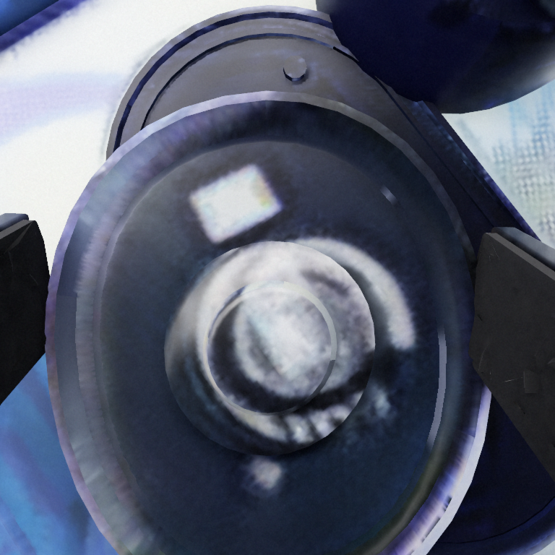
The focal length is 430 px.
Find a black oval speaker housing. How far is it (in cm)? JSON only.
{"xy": [313, 388], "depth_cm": 7.2}
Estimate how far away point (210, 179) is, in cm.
8.6
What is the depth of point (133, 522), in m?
0.079
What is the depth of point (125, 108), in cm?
12.8
